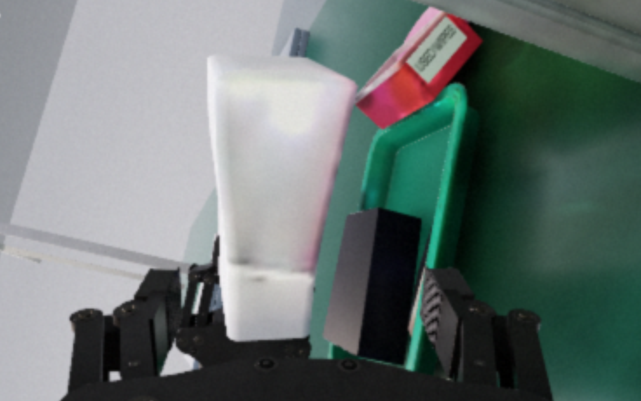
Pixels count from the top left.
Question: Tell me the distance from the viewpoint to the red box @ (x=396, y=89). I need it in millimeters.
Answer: 517 millimeters

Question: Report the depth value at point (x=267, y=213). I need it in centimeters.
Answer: 26.2 centimeters

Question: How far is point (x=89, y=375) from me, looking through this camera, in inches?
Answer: 4.3 inches

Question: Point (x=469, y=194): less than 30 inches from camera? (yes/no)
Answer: yes

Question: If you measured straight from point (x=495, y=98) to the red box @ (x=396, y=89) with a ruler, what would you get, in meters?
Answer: 0.091 meters

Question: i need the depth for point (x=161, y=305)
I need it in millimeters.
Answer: 137 millimeters

